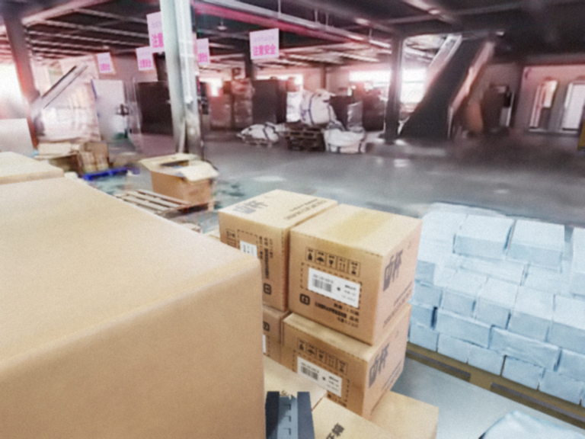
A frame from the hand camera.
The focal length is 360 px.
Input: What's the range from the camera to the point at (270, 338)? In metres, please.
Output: 0.522 m
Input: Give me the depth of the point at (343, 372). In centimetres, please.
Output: 44.4 cm
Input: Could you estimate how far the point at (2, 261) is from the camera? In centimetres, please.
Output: 7.3 cm
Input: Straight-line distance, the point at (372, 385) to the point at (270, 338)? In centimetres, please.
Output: 15.4 cm
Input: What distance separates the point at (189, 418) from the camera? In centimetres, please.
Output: 6.9 cm
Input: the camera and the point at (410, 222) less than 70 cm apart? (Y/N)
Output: Y
